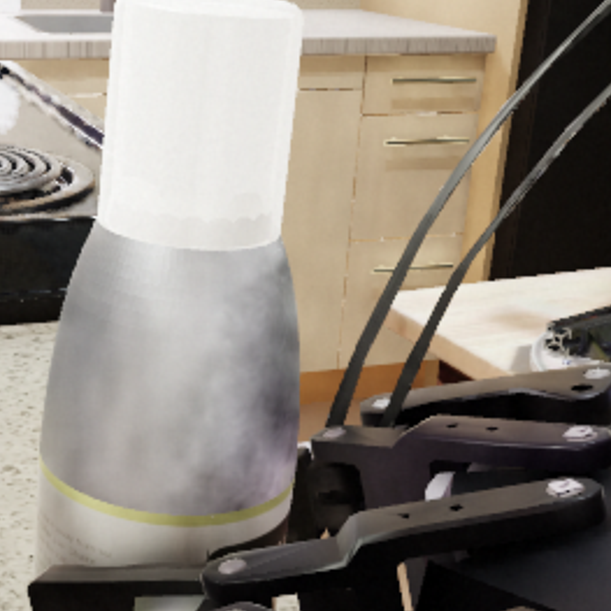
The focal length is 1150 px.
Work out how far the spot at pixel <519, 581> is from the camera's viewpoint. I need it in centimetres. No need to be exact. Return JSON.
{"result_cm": 19}

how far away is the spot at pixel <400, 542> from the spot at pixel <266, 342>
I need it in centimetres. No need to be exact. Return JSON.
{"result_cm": 4}

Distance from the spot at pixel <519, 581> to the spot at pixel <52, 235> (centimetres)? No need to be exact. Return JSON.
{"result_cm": 53}

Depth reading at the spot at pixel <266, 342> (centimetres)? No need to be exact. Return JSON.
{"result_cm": 21}

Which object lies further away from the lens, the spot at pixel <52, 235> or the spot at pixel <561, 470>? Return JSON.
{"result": "spot at pixel <52, 235>"}

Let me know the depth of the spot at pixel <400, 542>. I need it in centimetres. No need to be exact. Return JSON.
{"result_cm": 19}

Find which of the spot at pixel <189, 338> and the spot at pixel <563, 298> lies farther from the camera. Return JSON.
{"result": "spot at pixel <563, 298>"}

